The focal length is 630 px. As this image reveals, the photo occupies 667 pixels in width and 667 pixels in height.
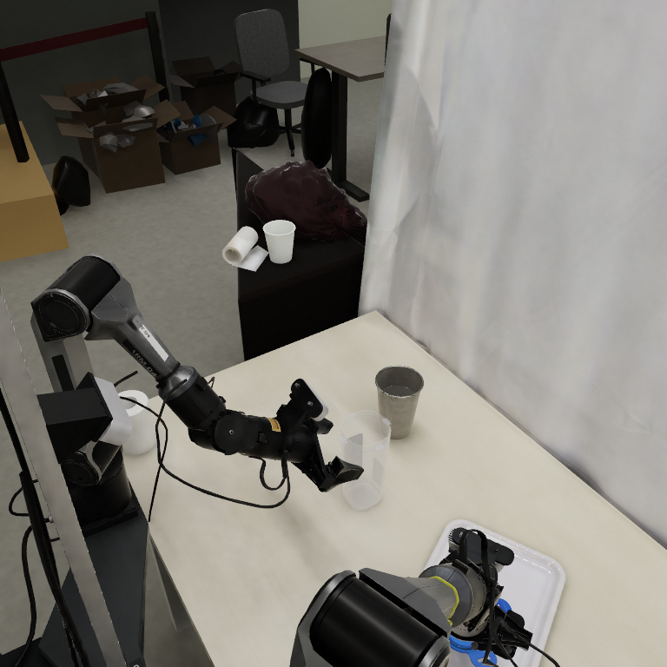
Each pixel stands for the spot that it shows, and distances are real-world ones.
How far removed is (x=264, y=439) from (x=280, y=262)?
708 mm

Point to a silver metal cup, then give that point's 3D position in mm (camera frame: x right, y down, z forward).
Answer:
[399, 390], at (126, 108, 1196)

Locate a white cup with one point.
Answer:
(282, 253)

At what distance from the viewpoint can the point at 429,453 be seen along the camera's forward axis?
117.5 cm

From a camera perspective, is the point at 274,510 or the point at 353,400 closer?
the point at 274,510

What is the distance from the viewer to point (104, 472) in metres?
0.935

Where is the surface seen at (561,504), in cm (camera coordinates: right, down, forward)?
(39.1, 29.3, 108.5)

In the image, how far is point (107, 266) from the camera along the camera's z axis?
0.778 metres

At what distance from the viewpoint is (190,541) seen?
1.026 m

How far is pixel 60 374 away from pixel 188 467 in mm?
383

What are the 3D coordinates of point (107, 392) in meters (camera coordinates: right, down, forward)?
(-0.200, 0.052, 0.558)

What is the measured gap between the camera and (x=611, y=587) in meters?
0.962

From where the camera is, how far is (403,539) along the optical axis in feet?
3.375

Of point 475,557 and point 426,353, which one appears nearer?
point 475,557

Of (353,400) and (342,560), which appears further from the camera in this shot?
(353,400)

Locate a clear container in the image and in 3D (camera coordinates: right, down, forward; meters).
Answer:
(366, 425), at (0.054, 0.153, 1.047)

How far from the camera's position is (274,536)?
103.4cm

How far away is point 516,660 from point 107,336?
699mm

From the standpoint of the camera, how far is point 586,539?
1.029m

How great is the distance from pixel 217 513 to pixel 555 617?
0.551m
